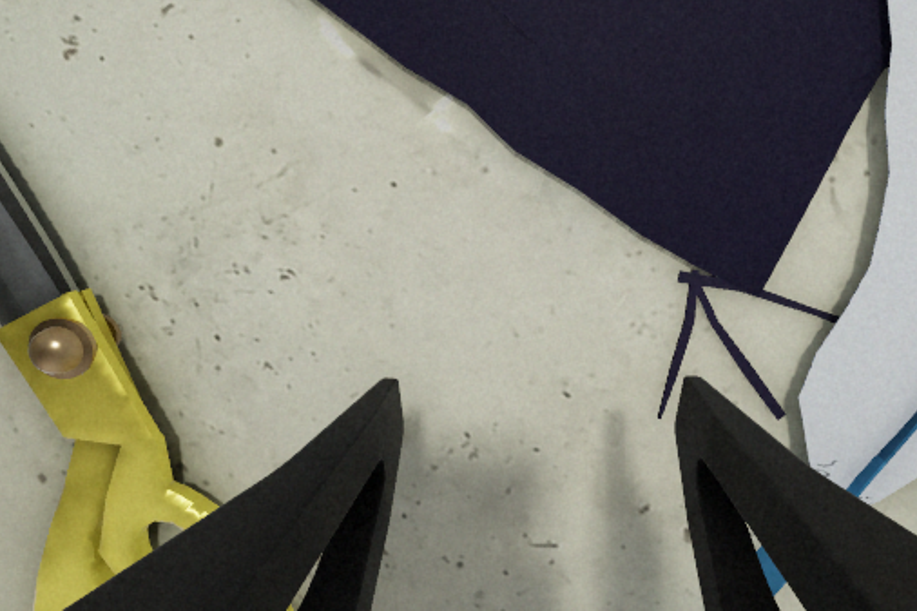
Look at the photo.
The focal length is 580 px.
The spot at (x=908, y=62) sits 13 cm from the gripper's fingertips.
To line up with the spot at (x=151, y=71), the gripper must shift left.
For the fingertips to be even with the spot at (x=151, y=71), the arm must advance 8 cm.
